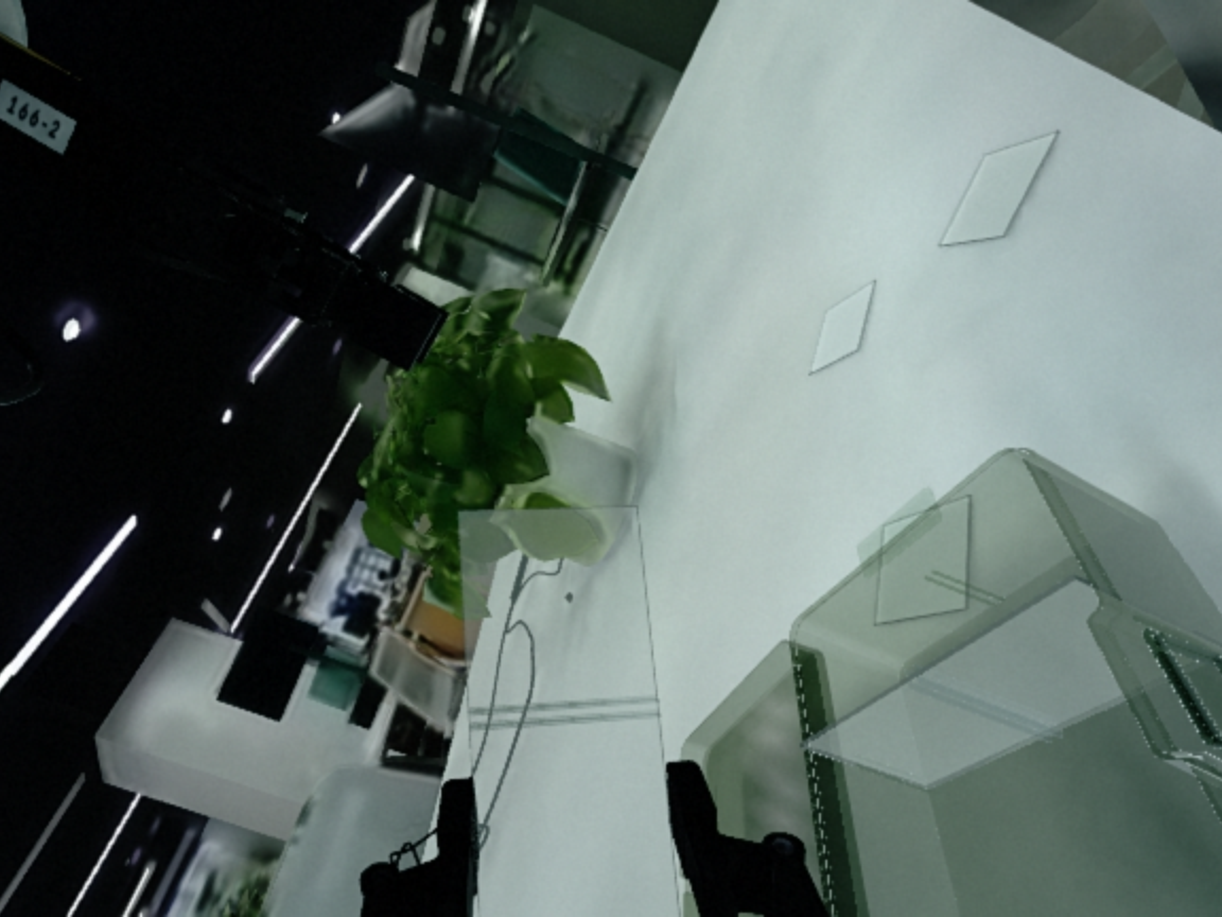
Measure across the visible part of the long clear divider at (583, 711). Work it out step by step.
Actual span ~ 4.9 cm
Edges: (469, 718), (659, 708)
Apparent span = sqrt((659 - 469)**2 + (718 - 708)**2) = 190 px
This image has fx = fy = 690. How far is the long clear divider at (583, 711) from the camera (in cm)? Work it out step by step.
Distance = focal length * actual span / apparent span = 690 * 4.9 / 190 = 17.8 cm
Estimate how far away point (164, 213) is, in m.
0.157
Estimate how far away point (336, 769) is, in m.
1.210
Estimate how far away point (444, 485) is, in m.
0.659
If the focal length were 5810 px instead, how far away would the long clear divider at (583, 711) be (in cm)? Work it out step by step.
Distance = focal length * actual span / apparent span = 5810 * 4.9 / 190 = 149.8 cm
